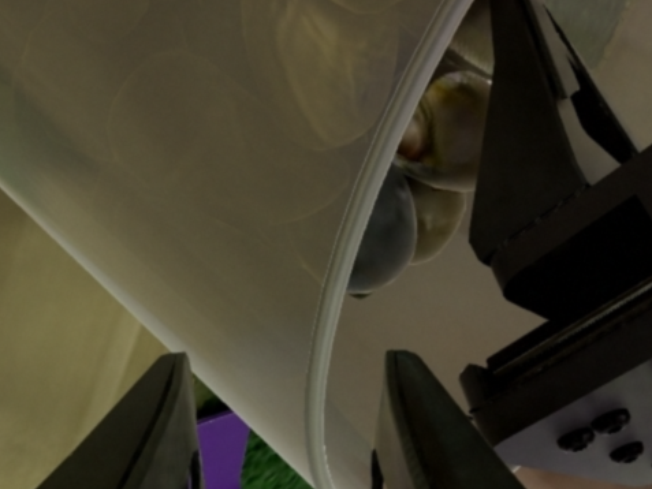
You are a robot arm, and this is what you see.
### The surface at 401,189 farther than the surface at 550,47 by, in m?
0.057

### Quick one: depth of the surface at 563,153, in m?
0.115

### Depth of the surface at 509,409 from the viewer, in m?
0.109

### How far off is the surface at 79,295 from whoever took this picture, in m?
0.278

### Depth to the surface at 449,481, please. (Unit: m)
0.067

